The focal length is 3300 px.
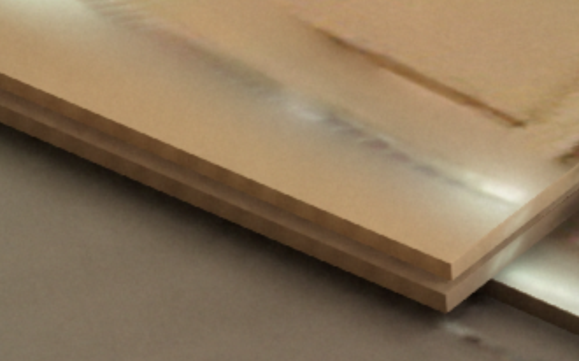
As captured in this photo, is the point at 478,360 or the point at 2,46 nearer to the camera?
the point at 478,360

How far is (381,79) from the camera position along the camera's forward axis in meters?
0.534

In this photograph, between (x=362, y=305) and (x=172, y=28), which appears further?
(x=172, y=28)

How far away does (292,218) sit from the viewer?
51.6cm

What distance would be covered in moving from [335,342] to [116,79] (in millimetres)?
63

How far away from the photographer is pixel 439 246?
0.503 meters

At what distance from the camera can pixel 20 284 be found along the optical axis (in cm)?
52.2

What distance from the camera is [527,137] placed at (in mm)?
521

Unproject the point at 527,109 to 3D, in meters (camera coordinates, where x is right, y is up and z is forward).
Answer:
(0.038, 0.011, 0.526)

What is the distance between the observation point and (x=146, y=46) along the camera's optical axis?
545mm

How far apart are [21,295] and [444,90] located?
2.97 inches

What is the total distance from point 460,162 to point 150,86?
5.5 cm

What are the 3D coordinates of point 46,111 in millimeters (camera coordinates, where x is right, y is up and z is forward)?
(-40, 11, 540)

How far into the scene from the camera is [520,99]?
52.8 centimetres

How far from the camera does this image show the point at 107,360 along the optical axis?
50.8cm

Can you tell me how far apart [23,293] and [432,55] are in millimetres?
78
